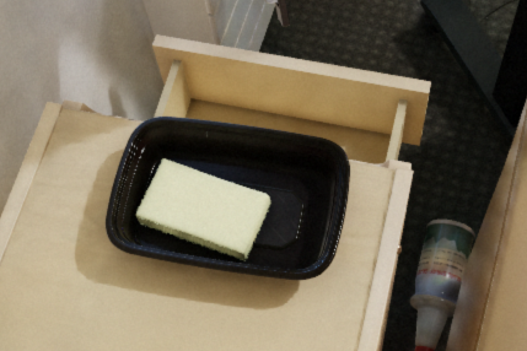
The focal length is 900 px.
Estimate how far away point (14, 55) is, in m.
1.05
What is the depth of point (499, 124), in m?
1.68
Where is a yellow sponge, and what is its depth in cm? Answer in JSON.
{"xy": [208, 221], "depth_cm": 86.5}
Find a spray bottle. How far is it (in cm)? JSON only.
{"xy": [448, 253], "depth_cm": 155.7}
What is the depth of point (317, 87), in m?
1.24
